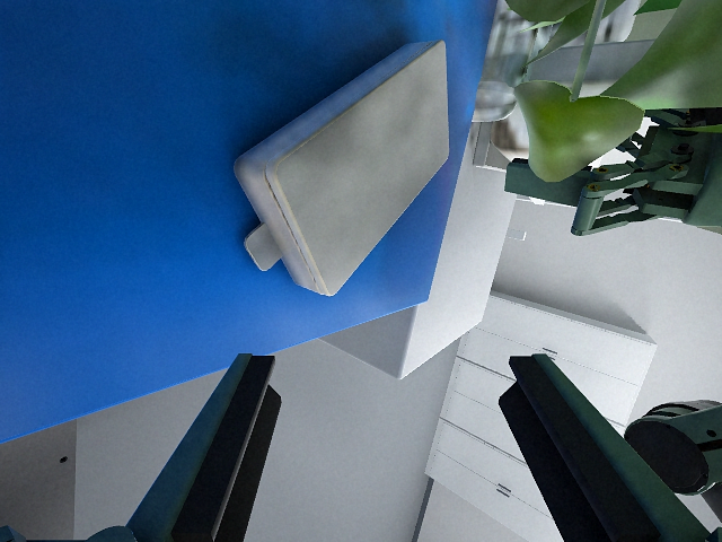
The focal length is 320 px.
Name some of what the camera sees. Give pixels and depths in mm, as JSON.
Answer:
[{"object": "shallow rectangular container", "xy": [254, 182], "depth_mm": 148}, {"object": "green potted plant", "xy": [583, 128], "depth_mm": 104}]

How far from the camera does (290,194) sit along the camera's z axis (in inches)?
5.81

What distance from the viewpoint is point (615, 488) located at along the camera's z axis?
0.220 ft

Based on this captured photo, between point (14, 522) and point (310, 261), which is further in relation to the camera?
point (14, 522)

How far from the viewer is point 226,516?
74 mm

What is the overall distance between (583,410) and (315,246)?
0.130m

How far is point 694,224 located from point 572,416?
0.187 metres

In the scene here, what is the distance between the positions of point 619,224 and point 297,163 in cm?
20.1

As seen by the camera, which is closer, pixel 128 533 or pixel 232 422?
pixel 128 533

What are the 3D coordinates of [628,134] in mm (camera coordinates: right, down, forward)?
(83, -42, 99)

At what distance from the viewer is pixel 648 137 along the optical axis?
215 mm

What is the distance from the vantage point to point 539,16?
3.73 inches

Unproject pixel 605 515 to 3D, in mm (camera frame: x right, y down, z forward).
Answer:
(48, 48, 63)

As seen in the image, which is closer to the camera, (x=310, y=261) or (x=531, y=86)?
(x=531, y=86)

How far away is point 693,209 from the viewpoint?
7.14 inches

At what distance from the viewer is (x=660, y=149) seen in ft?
0.667

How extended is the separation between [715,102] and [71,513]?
887mm

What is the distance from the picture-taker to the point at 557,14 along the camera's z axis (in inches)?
3.71
